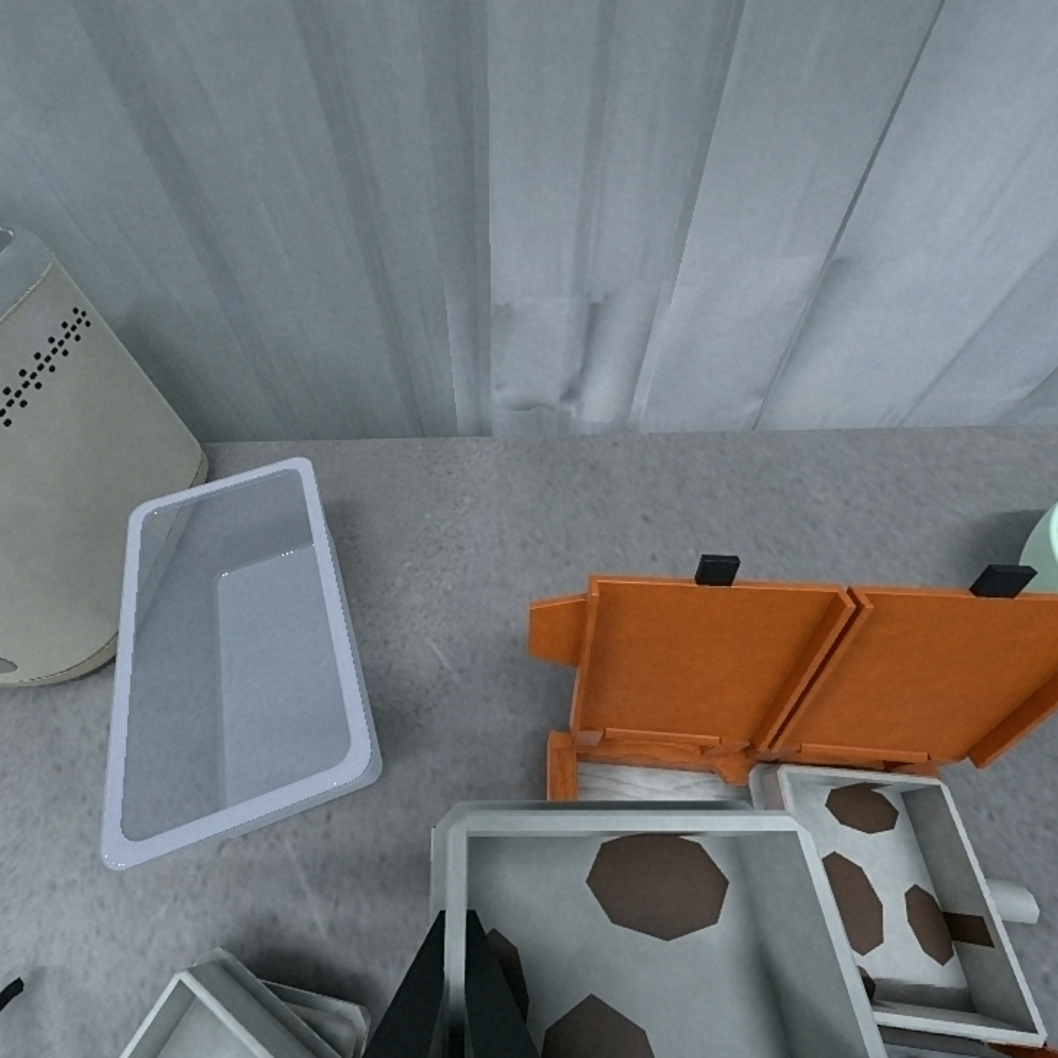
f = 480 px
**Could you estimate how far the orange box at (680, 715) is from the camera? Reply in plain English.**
It's roughly 7.2 inches from the lens.

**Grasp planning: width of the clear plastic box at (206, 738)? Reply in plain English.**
That'd be about 4.2 inches.

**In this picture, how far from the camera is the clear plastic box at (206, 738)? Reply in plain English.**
The clear plastic box at (206, 738) sits about 9.7 inches away.

